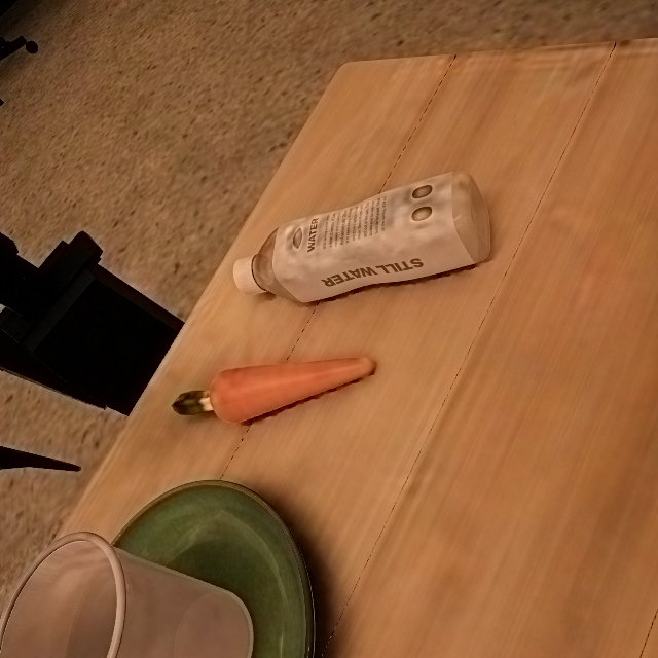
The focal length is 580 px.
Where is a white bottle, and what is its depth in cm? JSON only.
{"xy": [386, 241], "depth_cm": 40.9}
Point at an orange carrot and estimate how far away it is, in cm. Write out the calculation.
Location: (242, 401)
Edges: (265, 365), (279, 406)
Apparent span = √((279 - 265)² + (406 - 365)²) = 43 px
True span ≈ 3.4 cm
Depth = focal length · true span / apparent span = 580 · 3.4 / 43 = 45.9 cm
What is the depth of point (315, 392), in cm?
43.4
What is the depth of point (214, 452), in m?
0.473
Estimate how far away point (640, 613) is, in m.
0.282
